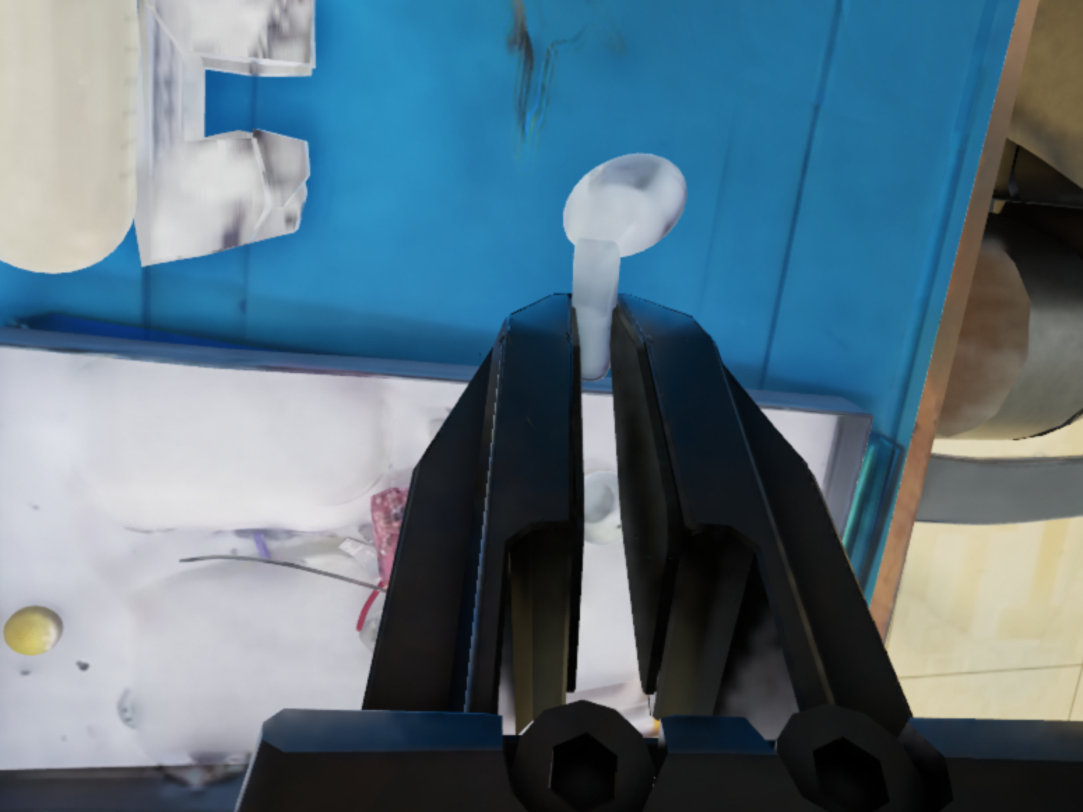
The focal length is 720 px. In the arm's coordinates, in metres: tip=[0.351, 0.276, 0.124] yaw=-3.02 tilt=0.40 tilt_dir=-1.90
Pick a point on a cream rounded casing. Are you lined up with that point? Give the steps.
Cream rounded casing: at (85, 115)
Where the gripper would land: (537, 258)
Error right in the picture ≈ -0.069 m
Error up in the picture ≈ 0.028 m
Picture right, in the arm's axes = (cos(yaw), sin(yaw)) = (cos(-3.02), sin(-3.02)) = (-0.993, -0.121)
Picture up, in the arm's axes = (-sin(yaw), cos(yaw)) = (0.121, -0.993)
Move = error right × picture right + error up × picture up = -0.069 × (-0.993, -0.121) + 0.028 × (0.121, -0.993) = (0.072, -0.019) m
New position = tip + move = (0.351, 0.276) + (0.072, -0.019) = (0.423, 0.257) m
Distance to move = √(0.072² + (-0.019)²) = 0.074 m
Lined up (within 0.02 m)? 0.074 ≥ 0.02, so no
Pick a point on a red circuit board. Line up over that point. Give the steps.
Red circuit board: at (376, 559)
Where the gripper would land: (537, 258)
Error right in the picture ≈ -0.036 m
Error up in the picture ≈ -0.065 m
Picture right, in the arm's axes = (cos(yaw), sin(yaw)) = (cos(-3.02), sin(-3.02)) = (-0.993, -0.121)
Picture up, in the arm's axes = (-sin(yaw), cos(yaw)) = (0.121, -0.993)
Move = error right × picture right + error up × picture up = -0.036 × (-0.993, -0.121) + (-0.065) × (0.121, -0.993) = (0.028, 0.069) m
New position = tip + move = (0.351, 0.276) + (0.028, 0.069) = (0.379, 0.345) m
Distance to move = √(0.028² + 0.069²) = 0.074 m
Lined up already (within 0.02 m)? 0.074 ≥ 0.02, so no
